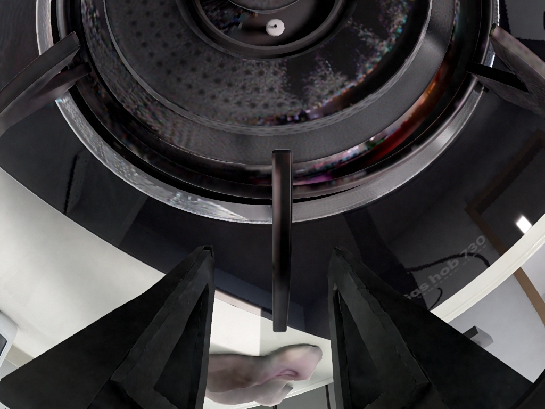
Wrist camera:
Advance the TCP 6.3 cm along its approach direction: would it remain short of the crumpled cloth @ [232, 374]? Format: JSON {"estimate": false}
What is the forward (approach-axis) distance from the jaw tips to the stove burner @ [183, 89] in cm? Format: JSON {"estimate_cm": 1.4}
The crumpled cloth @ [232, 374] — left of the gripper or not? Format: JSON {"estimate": true}
